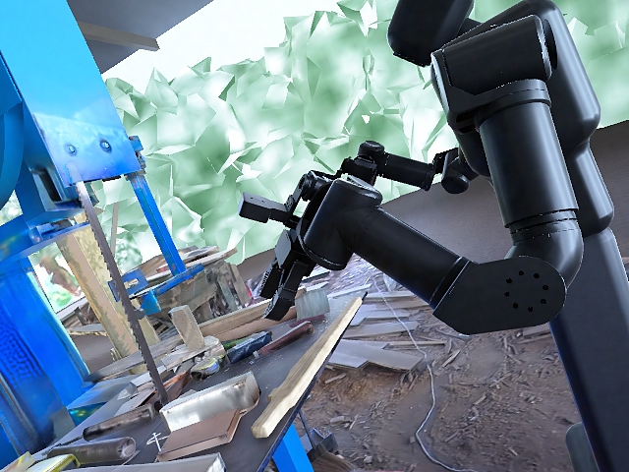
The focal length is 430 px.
What is the depth value of the brown board at (176, 445)? A rough figure will do. Say it as you would aloud.
Answer:
Seventy-one centimetres.
I need to know which is nearer the camera, pixel (206, 447) or pixel (330, 471).
Answer:
Pixel (206, 447).
From where the camera stands, is the dark round rod at (114, 445) or pixel (13, 254) closer?
Answer:
The dark round rod at (114, 445).
Find the depth of pixel (53, 24). A rough figure will do. Say it as you would aloud.
Answer:
Eighty-six centimetres.
Distance, the dark round rod at (114, 445) to the pale yellow stick at (281, 395)? A rough figure will do. Say it as you would aloud.
Answer:
Thirty-one centimetres.
How far apart are pixel (330, 471) and the brown board at (176, 445) in real space, point to point? A rough figure will do. Say it as you would aloud.
Answer:
One hundred seventeen centimetres.
